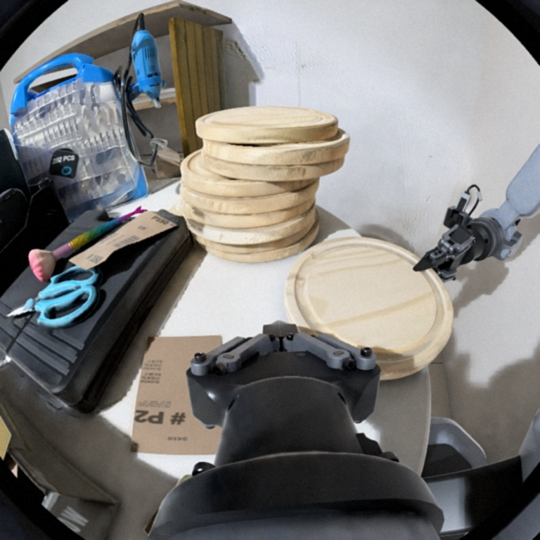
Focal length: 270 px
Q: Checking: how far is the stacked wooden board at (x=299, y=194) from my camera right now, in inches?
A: Around 12.4in.
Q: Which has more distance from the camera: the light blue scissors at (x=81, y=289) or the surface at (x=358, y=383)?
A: The light blue scissors at (x=81, y=289) sits farther back.
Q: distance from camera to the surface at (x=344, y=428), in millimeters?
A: The camera is 64mm from the surface at (x=344, y=428).
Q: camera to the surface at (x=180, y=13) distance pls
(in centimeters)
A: Its depth is about 46.1cm.
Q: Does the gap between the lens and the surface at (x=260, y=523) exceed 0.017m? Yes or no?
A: Yes.
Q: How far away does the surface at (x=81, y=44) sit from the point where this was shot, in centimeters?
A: About 46.6cm.
